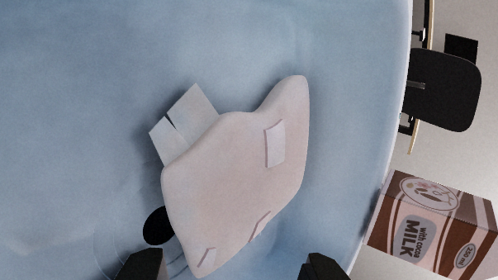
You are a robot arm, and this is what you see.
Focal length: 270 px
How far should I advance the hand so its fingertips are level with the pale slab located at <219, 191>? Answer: about 0.8 centimetres
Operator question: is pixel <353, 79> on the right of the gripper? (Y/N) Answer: Y
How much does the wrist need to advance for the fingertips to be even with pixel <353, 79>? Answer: about 5.6 centimetres
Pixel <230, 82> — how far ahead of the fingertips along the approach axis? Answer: about 3.5 centimetres
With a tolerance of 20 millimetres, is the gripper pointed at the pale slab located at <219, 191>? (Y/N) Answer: N
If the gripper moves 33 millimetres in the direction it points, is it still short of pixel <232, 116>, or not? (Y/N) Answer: N
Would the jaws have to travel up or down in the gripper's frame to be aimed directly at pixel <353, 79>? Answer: up
